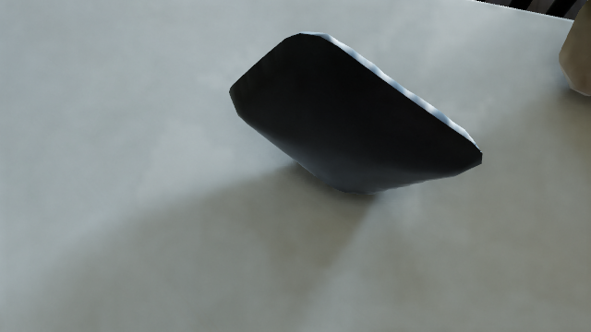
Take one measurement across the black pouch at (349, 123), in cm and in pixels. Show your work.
Real size ≈ 9.5 cm
Edges: (259, 60), (429, 180)
Apparent size = sqrt((429 - 259)^2 + (180 - 60)^2) = 208 px
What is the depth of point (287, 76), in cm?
20.0
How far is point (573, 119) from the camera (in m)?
0.308
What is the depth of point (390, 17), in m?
0.335
